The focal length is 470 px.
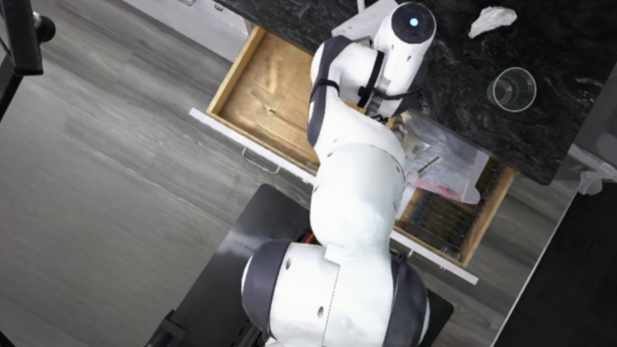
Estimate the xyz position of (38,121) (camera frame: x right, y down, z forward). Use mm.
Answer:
(-1132, -217, 1937)

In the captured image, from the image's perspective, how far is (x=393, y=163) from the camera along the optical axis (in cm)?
55.1

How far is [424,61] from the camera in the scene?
76.2 cm

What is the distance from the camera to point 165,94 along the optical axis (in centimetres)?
195.2

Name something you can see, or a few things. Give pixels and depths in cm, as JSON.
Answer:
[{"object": "black slotted rack", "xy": [416, 224], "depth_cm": 123.8}, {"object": "white crumpled tissue", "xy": [489, 19], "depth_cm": 106.5}, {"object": "clear plastic cup", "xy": [507, 89], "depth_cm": 110.8}]

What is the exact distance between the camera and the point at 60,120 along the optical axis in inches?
76.35

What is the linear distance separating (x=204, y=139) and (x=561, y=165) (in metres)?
1.320

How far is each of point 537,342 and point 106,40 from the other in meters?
2.213

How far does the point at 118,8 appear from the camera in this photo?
1957 millimetres

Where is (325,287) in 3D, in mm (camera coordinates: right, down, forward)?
(18, 122, 498)

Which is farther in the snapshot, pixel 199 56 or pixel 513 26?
pixel 199 56

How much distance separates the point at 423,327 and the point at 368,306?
0.067 metres

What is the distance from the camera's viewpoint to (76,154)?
1937mm

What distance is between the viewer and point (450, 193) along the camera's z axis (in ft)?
3.938

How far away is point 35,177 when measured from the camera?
193.1 centimetres

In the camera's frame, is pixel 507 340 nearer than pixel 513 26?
No

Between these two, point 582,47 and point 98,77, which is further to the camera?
point 98,77

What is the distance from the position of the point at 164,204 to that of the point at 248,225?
865 millimetres
